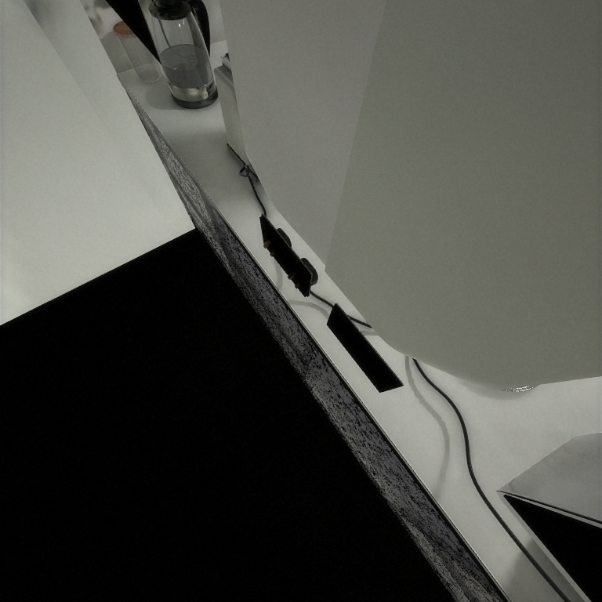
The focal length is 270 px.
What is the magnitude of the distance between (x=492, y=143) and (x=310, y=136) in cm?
15.5

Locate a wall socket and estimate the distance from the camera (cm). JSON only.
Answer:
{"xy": [354, 342], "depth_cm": 40.2}

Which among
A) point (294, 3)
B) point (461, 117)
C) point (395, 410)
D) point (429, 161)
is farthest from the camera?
point (395, 410)

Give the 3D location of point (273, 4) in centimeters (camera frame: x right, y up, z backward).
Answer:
(-1.9, 21.0, -19.2)

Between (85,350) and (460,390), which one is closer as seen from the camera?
(460,390)

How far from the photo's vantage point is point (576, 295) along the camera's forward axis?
0.13m

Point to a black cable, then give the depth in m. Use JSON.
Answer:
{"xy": [459, 416], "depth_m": 0.553}

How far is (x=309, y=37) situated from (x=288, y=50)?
2.9cm

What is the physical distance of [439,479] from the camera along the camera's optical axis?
53.2cm

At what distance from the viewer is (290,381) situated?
4.807 feet

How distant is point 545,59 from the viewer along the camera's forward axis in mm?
98

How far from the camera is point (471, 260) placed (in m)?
0.17

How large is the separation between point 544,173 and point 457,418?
1.964ft

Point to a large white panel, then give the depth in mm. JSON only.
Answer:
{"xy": [276, 44], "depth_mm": 212}

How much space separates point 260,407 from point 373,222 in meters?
1.36

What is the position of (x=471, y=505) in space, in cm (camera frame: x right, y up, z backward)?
(32.5, -39.0, -51.7)

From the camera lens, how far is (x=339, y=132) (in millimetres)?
206

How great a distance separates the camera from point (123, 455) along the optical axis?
4.282 ft

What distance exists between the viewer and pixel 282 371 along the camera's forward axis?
1.49 m

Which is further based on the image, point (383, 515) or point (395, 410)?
point (383, 515)
